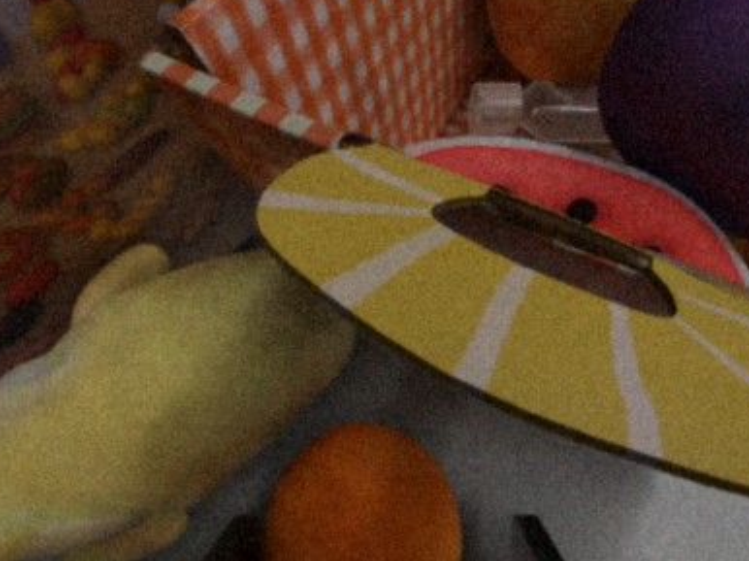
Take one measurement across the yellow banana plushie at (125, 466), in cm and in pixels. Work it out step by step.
Real size ≈ 5.9 cm
Opposite edges: (21, 363), (186, 527)
Size in the image = √((186 − 21)² + (527 − 363)²) = 233 px
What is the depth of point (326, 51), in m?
0.124
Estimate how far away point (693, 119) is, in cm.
11.4
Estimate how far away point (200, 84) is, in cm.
8.5
